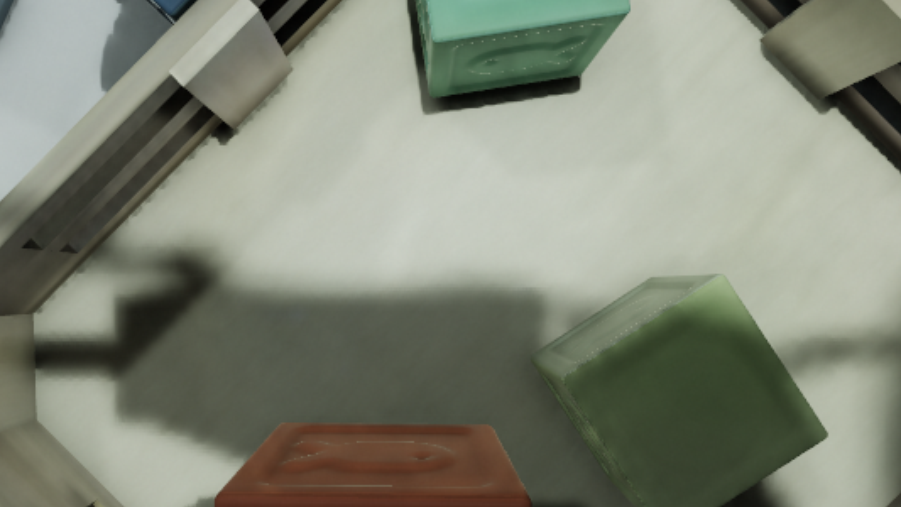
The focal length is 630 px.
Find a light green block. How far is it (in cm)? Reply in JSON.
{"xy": [715, 431], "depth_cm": 17.1}
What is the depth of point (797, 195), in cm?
22.1
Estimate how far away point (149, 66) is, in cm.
17.5
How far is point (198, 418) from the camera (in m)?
0.226
